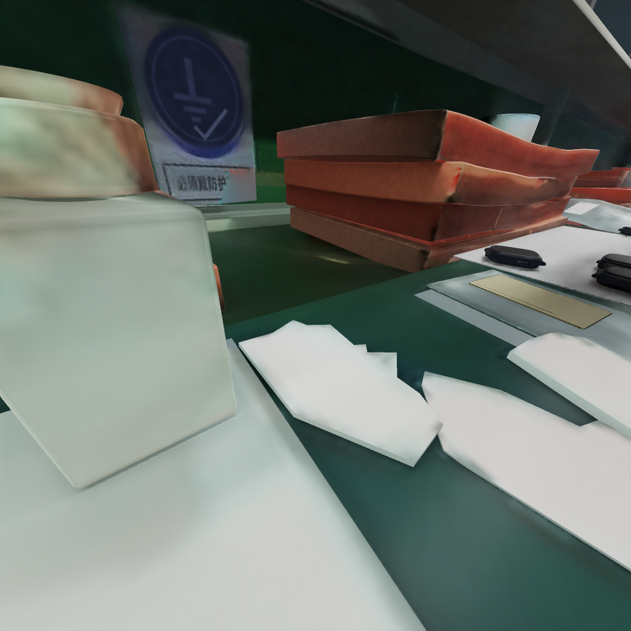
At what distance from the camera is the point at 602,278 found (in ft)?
0.813

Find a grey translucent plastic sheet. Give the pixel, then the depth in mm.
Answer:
[482,307], 197 mm

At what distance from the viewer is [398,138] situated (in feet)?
0.864

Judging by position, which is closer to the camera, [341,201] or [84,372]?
[84,372]

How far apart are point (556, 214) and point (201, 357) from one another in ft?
2.356

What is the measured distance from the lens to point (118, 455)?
81 mm

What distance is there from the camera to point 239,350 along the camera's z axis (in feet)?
0.468

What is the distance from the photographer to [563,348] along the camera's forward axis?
151mm

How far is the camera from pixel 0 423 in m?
0.098

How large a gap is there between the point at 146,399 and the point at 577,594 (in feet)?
0.424

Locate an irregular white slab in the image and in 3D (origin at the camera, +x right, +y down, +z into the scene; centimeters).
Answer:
[567, 363], at (13.7, 2.6, 13.9)

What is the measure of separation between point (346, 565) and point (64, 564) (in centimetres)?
7.3

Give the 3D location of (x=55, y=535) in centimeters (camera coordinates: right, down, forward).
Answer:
(-7.2, 6.0, 7.1)

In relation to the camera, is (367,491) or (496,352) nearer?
(367,491)

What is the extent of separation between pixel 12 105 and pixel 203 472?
3.98 inches

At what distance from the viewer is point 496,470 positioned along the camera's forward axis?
0.091 m

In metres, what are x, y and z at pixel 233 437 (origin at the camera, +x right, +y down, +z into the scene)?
(-0.031, 0.046, 0.098)

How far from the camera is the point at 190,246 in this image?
0.069 m
